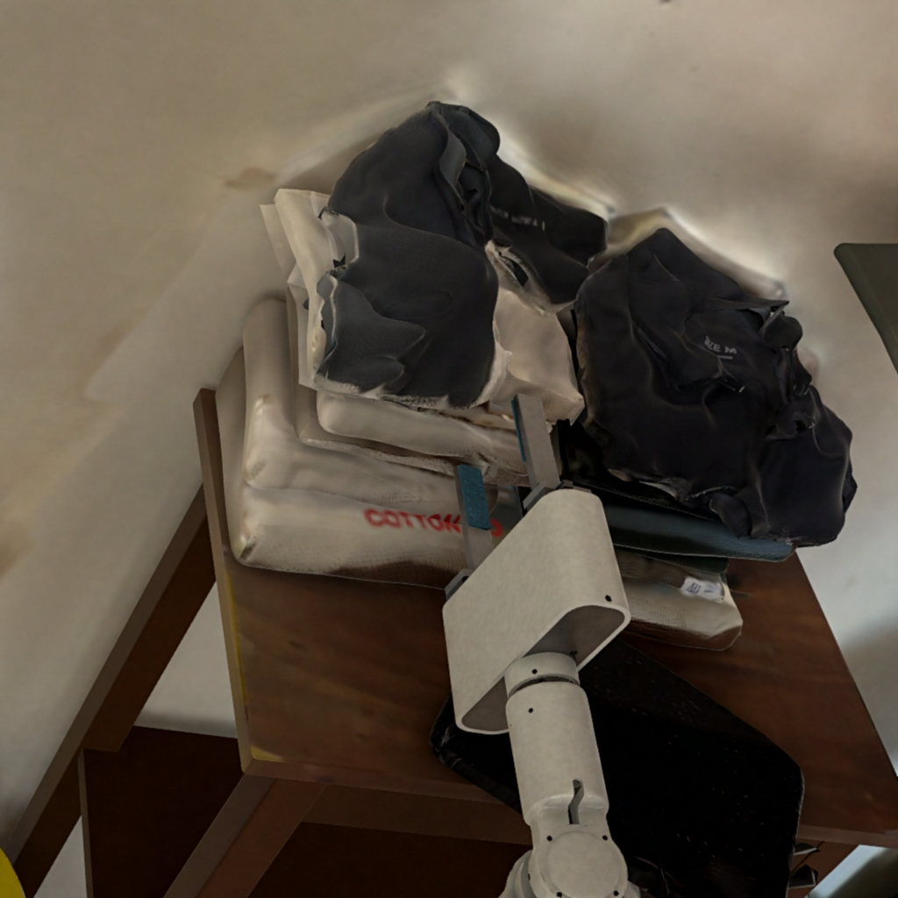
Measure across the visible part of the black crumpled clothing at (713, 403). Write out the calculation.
True size ≈ 17.4 cm
Opposite edges: (662, 489), (776, 299)
Size in the image = √((776 − 662)² + (489 − 299)²) = 222 px
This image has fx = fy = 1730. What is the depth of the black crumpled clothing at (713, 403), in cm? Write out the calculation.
Distance from the camera = focal length × true size ÷ size in the image = 1730 × 17.4 ÷ 222 = 135.6 cm
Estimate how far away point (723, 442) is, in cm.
135.3
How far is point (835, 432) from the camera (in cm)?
146.2
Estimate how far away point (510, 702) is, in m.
1.073
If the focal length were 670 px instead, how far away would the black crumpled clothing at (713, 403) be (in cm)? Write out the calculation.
Distance from the camera = focal length × true size ÷ size in the image = 670 × 17.4 ÷ 222 = 52.5 cm
